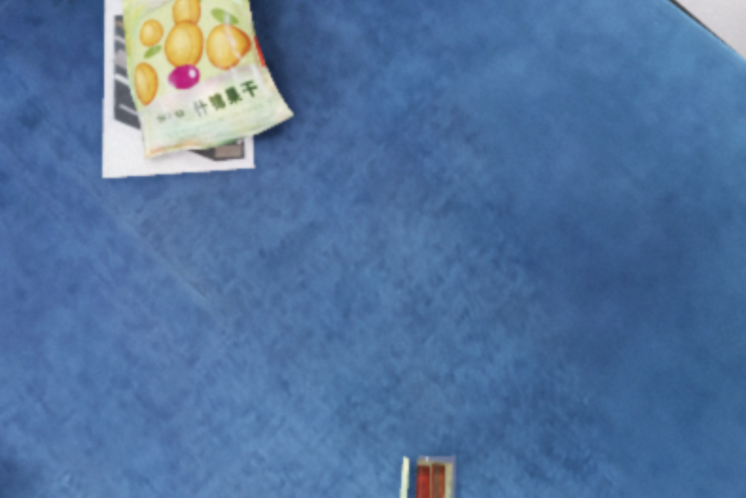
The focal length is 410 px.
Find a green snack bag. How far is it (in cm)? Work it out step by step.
Location: (184, 59)
Endpoints: (128, 74), (259, 48)
Apparent size = √((259 - 128)² + (74 - 48)²) = 134 px
True size ≈ 8.2 cm
Depth = focal length × true size / apparent size = 410 × 8.2 / 134 = 25.1 cm
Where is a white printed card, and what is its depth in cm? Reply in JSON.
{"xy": [114, 161], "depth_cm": 24.7}
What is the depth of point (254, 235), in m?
0.242
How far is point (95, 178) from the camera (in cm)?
24.7
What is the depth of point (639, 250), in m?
0.240
